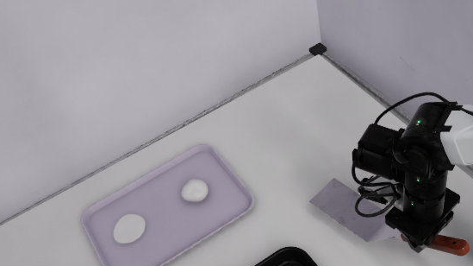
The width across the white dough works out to 5.2 cm.
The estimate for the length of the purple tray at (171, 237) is 31.3 cm.
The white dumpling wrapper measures 6.2 cm across.
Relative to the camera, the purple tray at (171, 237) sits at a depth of 110.6 cm.
